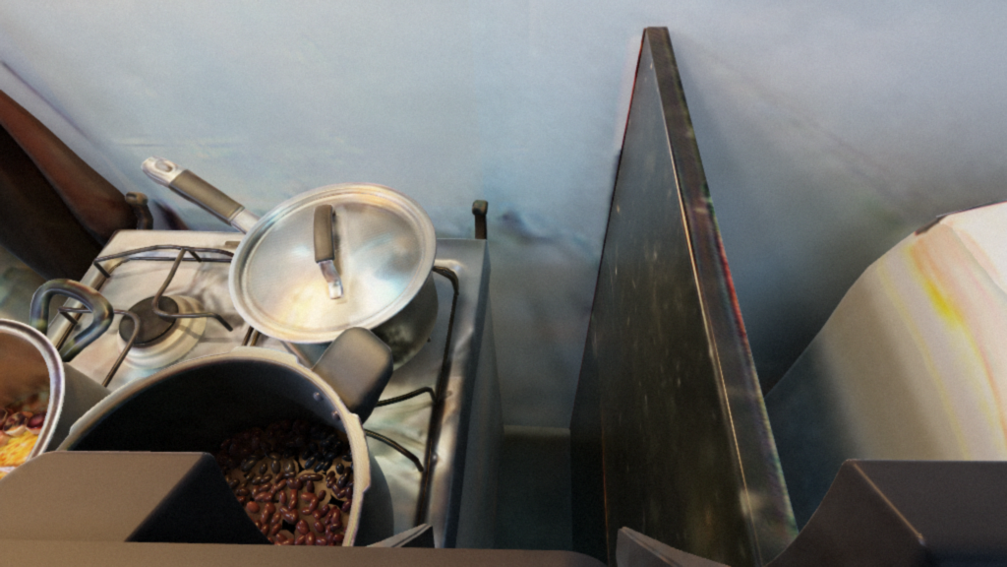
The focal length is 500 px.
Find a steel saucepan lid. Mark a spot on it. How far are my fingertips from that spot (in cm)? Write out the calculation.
Where the fingertips would meet: at (524, 538), depth ≈ 14.9 cm
Steel saucepan lid: at (299, 257), depth ≈ 44.5 cm
Ahead = object depth - fingertip depth = 44.5 - 14.9 = 29.6 cm
Right of the fingertips ≈ -18.7 cm
Down from the fingertips ≈ -9.9 cm
Total distance = sqrt(ahead^2 + right^2 + down^2) = sqrt(29.6^2 + (-18.7)^2 + (-9.9)^2) = 36.4 cm
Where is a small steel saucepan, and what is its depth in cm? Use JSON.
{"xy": [193, 183], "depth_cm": 50.8}
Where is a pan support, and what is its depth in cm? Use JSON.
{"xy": [105, 274], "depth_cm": 62.5}
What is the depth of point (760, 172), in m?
0.616
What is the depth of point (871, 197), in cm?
63.6
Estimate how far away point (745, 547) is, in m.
0.230
